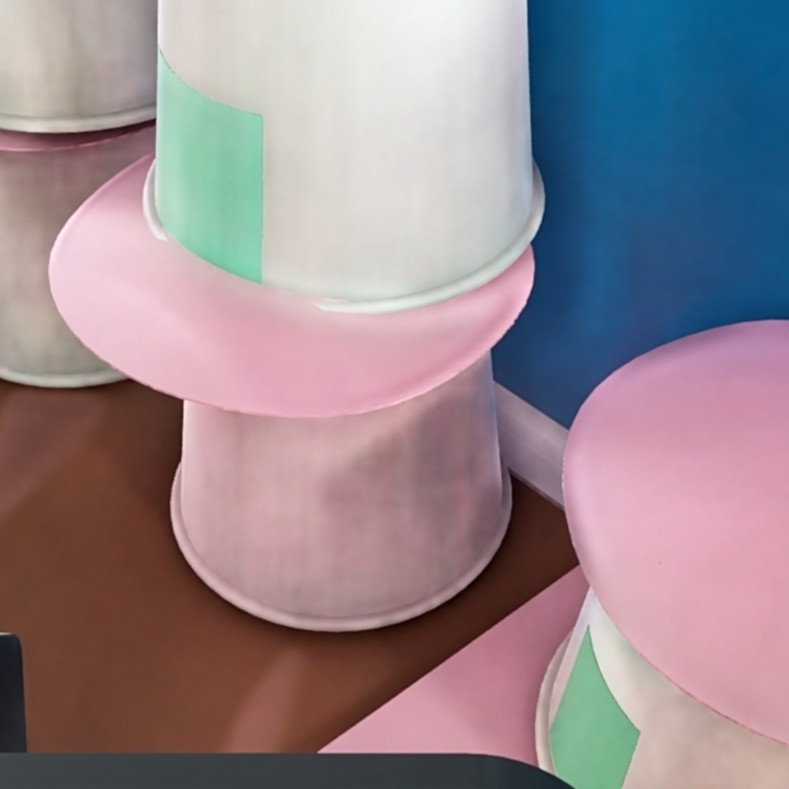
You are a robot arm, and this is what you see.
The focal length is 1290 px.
Question: Distance between end-effector fingertips and pixel (443, 60) (meters)? Leave out the unit.
Answer: 0.097

Question: side-to-side offset of pixel (84, 12) from fingertips
(in meters) Leave out the unit. Positive means right.
Answer: -0.067

Question: In the image, to point at pixel (84, 12), up or down for the end effector?
Answer: up

Question: Sideways distance, fingertips to pixel (211, 555) (meters)? Leave out the unit. Positive means right.
Answer: -0.048

Question: What is the projected distance from the fingertips to pixel (84, 12) along the approach direction (meters)? Leave out the unit.
Answer: 0.120

